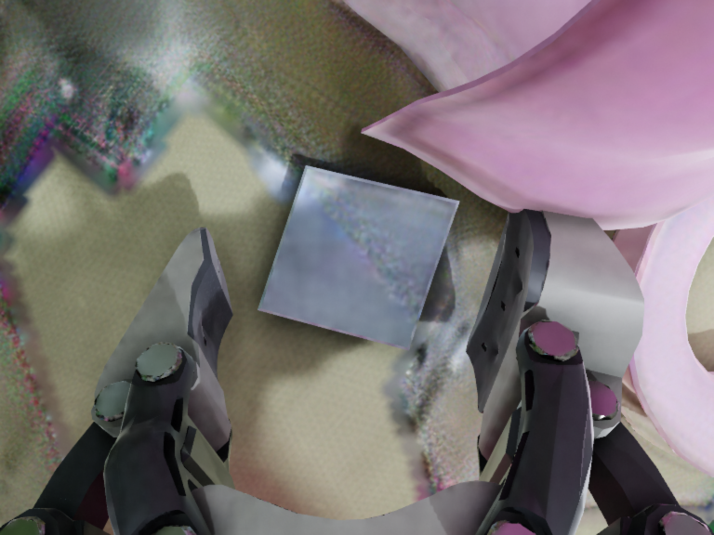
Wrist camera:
- the spot at (596,390)/the spot at (450,61) farther from lens: spot at (450,61)
- point-to-point distance the spot at (572,277)–the spot at (596,390) (metres): 0.02
- 3D distance between the spot at (450,61) and the spot at (575,265) (metres): 0.08
- the spot at (572,277) depth (metres): 0.08
